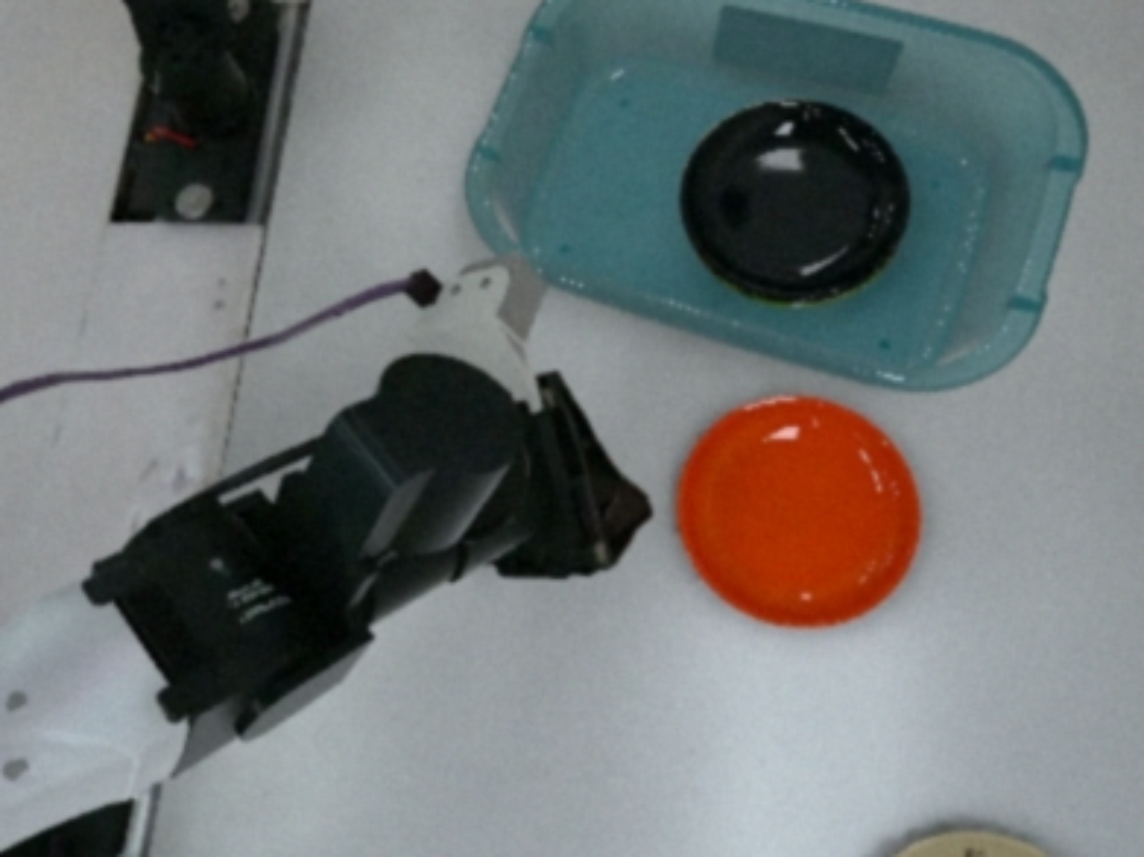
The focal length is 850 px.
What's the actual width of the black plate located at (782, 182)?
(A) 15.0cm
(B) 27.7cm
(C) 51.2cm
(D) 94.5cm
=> (A)
